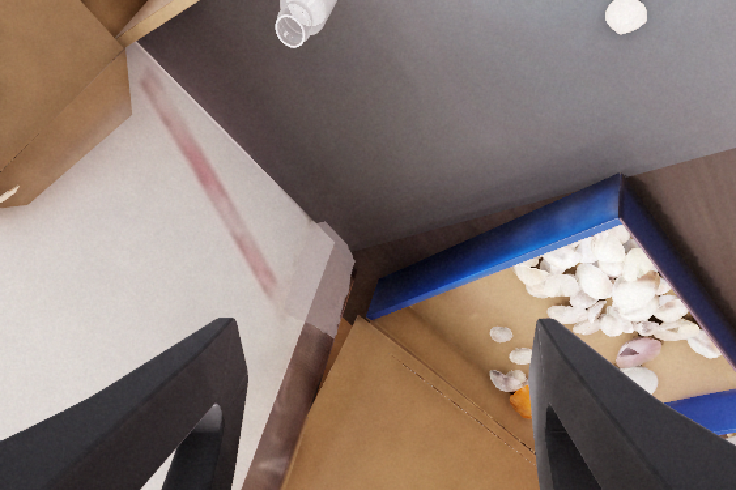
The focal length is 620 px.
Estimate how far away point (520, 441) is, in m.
0.603
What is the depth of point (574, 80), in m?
0.341
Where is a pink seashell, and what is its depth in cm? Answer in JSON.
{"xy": [629, 359], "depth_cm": 51.2}
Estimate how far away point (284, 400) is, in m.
0.409
